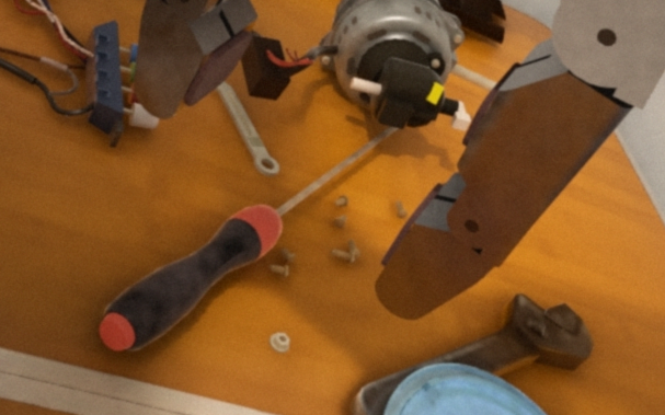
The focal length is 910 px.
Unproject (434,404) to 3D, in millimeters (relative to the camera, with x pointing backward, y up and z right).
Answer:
(-451, -96, 50)

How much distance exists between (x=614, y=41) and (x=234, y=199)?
0.304 meters

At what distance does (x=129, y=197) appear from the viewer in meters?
0.462

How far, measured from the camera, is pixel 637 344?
606 mm

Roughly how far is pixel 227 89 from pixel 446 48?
15.4 centimetres

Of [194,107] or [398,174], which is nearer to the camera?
[194,107]

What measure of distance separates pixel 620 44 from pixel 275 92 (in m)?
0.334

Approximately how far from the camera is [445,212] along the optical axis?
0.305 m

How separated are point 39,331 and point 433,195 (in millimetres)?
178

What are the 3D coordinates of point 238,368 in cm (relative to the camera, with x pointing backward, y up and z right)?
(-42.0, -7.4, -4.3)

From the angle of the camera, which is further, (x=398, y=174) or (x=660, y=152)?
(x=660, y=152)

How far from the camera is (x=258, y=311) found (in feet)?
1.482

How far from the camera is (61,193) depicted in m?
0.440

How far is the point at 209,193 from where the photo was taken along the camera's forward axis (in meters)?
0.496

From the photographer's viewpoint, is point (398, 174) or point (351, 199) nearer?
point (351, 199)

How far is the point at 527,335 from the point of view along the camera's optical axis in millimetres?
528

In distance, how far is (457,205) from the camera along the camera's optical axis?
0.286 metres
